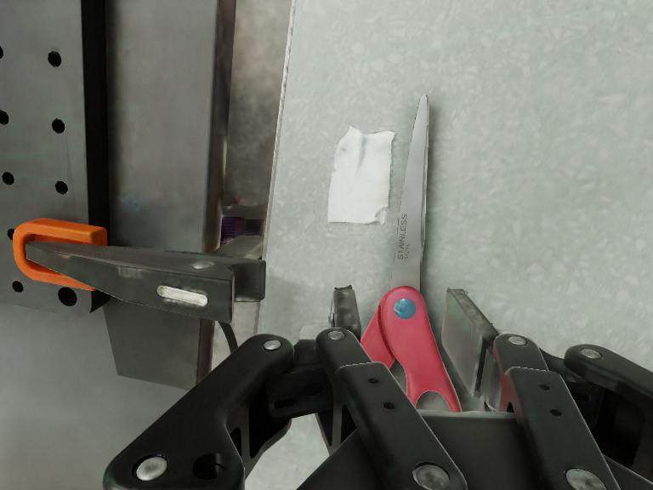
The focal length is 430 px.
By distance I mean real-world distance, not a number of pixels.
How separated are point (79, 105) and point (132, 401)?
0.15 m

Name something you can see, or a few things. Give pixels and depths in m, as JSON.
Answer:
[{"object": "red scissors", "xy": [390, 327], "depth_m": 0.192}]

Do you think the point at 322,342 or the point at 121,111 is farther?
the point at 121,111

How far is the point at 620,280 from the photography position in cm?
18.0

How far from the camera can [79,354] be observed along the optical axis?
225 millimetres

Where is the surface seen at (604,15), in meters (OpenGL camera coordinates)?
(0.101, 0.083, -0.156)

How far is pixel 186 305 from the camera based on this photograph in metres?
0.15

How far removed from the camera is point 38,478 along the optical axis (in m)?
0.26

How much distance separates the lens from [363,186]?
0.19m

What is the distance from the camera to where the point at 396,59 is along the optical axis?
0.17 m

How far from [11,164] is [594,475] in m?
0.22

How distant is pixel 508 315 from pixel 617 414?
76 mm

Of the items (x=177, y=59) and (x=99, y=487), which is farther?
(x=99, y=487)

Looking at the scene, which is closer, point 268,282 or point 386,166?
point 386,166

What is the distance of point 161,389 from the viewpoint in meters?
0.22

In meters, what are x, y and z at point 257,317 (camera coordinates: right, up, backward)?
(-0.034, -0.036, -0.213)

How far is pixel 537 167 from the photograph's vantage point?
17.3cm

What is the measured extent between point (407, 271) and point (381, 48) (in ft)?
0.30
